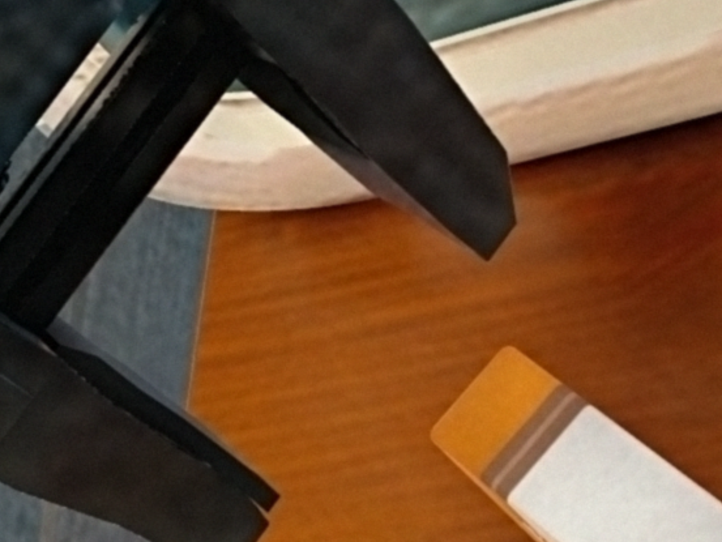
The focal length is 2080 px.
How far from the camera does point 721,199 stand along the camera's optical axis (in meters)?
0.35

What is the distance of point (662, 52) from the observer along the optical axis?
337mm

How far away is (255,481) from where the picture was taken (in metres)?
0.25

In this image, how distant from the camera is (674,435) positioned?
32.9cm

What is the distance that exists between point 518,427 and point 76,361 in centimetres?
7.5

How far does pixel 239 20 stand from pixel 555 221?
139mm

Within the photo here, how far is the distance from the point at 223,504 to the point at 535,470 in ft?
0.17

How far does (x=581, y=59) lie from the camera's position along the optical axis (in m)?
0.34

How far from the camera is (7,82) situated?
0.20 m

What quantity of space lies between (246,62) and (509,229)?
0.127ft

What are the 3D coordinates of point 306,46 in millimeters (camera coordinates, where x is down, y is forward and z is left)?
(-25, 235, 6)

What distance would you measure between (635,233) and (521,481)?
8.3 centimetres

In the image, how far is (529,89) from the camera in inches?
13.63

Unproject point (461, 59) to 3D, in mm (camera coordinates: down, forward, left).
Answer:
(-36, 351, -17)

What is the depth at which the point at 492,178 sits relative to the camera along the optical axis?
0.25 m

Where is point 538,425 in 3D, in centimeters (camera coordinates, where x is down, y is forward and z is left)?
(2.1, 28.4, -2.4)

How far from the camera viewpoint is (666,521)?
0.878 ft
